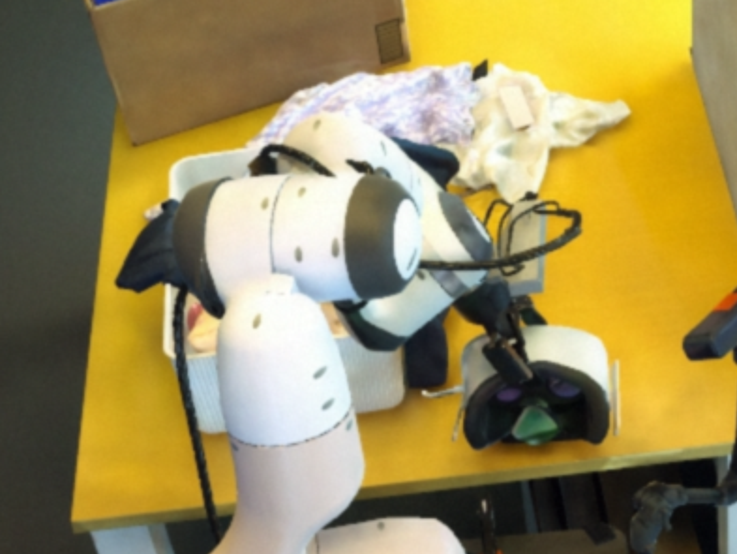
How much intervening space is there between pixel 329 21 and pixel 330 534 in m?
1.252

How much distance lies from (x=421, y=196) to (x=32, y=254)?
87.76 inches

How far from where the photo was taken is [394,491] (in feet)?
7.090

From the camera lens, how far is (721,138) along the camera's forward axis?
8.035 ft

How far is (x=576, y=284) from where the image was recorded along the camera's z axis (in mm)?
2351

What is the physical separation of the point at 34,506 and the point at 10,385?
321 millimetres

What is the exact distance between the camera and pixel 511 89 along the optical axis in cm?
259.7

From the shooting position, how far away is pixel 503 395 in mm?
2106

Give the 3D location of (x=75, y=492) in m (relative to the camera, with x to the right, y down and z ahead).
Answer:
(-0.369, 0.272, 2.212)

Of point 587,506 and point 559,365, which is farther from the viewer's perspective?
point 587,506

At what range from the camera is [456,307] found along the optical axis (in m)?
1.995

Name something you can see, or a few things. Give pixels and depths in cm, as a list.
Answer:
- vr headset (584,410): 209.2 cm
- cream cloth (507,153): 254.2 cm

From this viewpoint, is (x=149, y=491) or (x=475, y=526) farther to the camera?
(x=475, y=526)

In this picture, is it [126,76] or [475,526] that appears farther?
[475,526]

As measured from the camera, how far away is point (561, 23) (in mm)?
2768

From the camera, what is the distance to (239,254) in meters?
1.459

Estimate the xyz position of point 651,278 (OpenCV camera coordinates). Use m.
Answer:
(0.384, 0.003, 2.340)

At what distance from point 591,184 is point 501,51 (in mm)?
353
